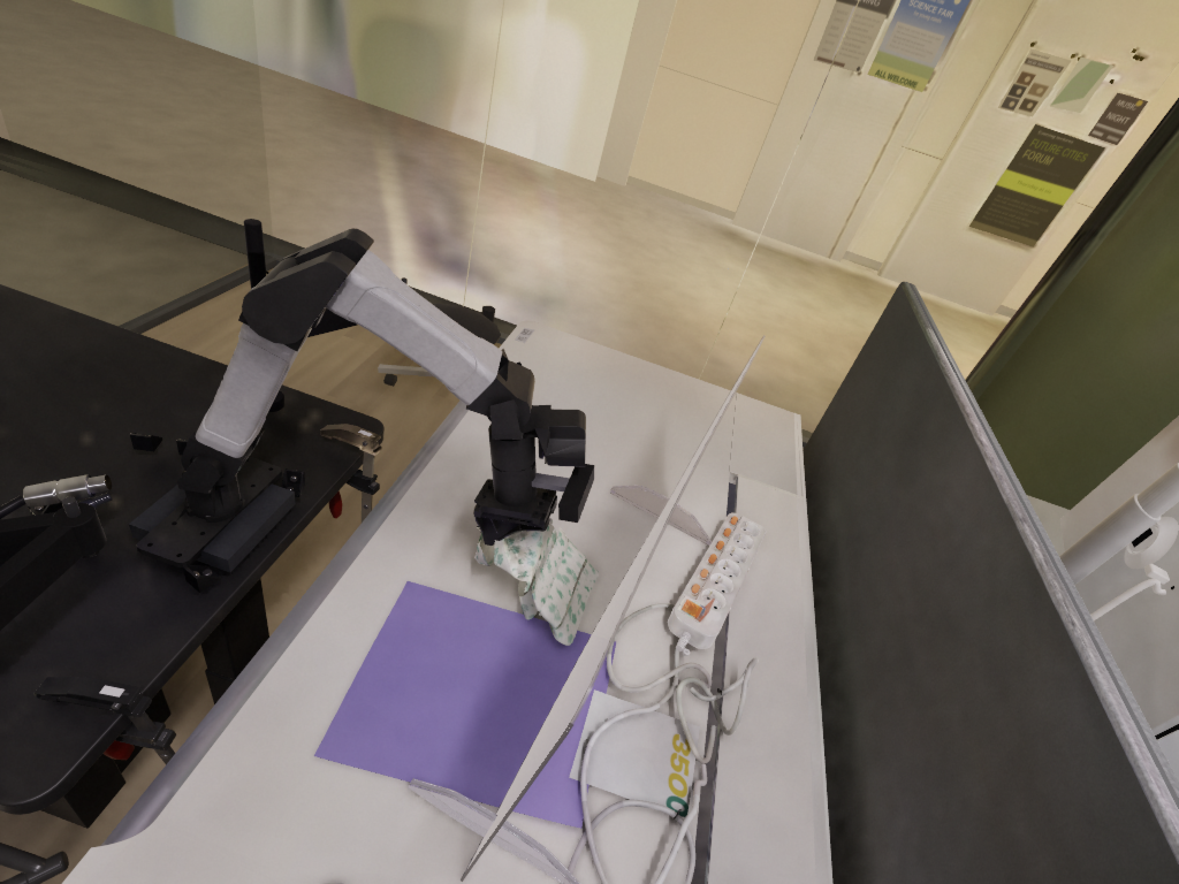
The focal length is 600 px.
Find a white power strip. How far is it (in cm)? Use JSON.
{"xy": [700, 610], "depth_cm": 91.7}
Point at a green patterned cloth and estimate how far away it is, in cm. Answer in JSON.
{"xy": [549, 591], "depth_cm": 86.4}
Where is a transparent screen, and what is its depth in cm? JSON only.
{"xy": [480, 816], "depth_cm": 63.7}
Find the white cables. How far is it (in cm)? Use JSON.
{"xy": [631, 802], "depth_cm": 72.2}
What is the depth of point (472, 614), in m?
0.871
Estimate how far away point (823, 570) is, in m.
1.180
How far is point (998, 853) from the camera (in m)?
0.553
